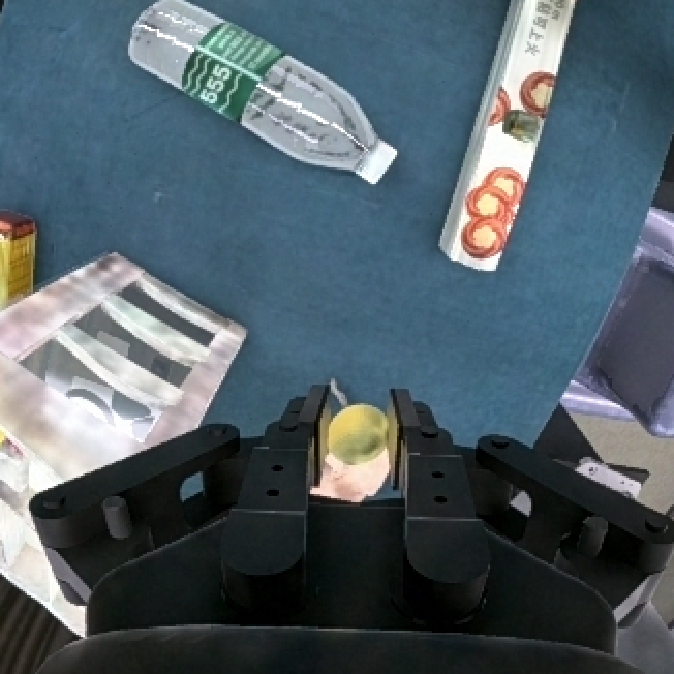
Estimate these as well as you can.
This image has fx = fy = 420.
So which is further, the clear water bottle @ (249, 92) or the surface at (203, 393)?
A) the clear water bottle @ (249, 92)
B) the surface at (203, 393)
B) the surface at (203, 393)
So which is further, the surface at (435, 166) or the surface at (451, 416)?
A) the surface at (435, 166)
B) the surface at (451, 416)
B) the surface at (451, 416)
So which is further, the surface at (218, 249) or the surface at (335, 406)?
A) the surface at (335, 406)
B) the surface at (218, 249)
A) the surface at (335, 406)
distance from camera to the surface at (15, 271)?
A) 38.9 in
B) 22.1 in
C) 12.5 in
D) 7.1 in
C) 12.5 in
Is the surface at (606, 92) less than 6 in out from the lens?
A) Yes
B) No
B) No
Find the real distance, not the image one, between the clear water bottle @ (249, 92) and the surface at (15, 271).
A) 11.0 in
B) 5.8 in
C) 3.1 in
A) 11.0 in
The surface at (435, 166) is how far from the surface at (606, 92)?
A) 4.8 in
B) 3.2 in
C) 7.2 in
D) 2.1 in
C) 7.2 in
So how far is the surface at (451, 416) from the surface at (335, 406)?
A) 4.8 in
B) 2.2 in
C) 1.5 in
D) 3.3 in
A) 4.8 in
